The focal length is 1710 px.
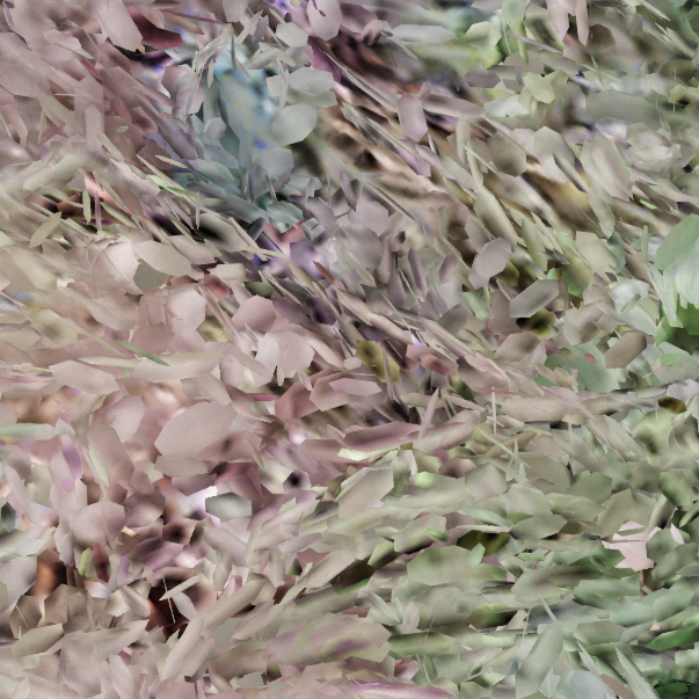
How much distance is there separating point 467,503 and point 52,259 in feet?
0.49

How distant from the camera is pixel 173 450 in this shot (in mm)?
472

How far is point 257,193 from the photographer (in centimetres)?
57.6

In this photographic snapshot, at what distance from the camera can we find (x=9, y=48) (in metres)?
0.53

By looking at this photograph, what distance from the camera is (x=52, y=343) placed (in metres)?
0.50

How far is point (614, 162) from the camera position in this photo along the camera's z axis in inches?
22.19

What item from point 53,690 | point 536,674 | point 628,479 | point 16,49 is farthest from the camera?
point 16,49

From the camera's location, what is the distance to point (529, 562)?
50.8cm

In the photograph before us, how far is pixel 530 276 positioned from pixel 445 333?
0.302 ft

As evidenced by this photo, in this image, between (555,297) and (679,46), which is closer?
(555,297)

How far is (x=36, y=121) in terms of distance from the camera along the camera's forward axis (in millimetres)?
549

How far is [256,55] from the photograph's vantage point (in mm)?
575

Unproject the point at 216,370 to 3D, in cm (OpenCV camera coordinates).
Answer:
(-3.8, 0.6, 49.2)

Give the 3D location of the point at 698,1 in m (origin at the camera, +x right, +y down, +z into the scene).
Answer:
(0.139, -0.138, 0.680)

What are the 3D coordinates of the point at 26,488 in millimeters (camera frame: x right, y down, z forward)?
(-89, 38, 472)

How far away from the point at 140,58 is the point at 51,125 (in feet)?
0.17

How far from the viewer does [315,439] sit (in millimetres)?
487

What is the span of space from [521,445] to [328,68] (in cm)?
19.1

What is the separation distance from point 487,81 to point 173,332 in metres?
0.17

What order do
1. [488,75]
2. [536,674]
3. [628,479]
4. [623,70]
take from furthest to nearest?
[623,70], [488,75], [628,479], [536,674]

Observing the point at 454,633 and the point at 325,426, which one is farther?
the point at 325,426

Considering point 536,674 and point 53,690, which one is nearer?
point 536,674

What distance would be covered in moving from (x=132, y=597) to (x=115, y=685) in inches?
1.90
